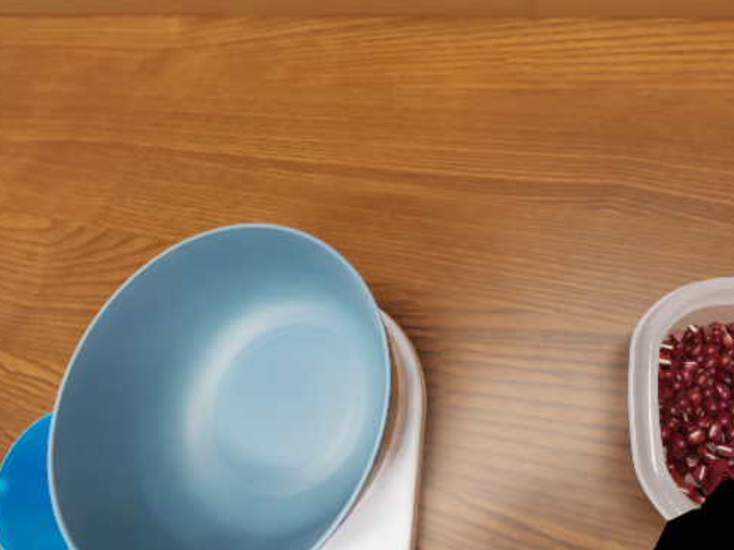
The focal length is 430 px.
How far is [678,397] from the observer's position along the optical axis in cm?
18.0

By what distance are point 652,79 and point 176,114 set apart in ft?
1.392

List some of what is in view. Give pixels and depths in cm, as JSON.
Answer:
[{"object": "blue bowl", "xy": [178, 503], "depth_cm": 24.0}]

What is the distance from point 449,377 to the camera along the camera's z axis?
265 mm

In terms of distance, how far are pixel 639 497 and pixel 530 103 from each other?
0.925 ft

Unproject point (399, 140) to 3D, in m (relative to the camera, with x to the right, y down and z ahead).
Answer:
(0.032, -0.108, 0.354)

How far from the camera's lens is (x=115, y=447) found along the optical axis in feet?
0.794

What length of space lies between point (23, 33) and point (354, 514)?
2.280 feet

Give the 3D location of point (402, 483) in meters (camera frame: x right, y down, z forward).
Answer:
(0.023, 0.117, 0.230)

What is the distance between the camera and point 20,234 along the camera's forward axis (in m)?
0.475

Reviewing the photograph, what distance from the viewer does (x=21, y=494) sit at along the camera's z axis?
312 mm

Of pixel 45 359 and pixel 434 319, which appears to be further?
pixel 45 359

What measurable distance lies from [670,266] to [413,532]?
223 millimetres

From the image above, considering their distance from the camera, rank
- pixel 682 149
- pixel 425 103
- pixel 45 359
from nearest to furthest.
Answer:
pixel 682 149
pixel 425 103
pixel 45 359

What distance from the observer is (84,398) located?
0.240 meters

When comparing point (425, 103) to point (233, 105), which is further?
point (233, 105)

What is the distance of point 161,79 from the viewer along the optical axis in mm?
494

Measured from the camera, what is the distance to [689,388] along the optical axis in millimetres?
186
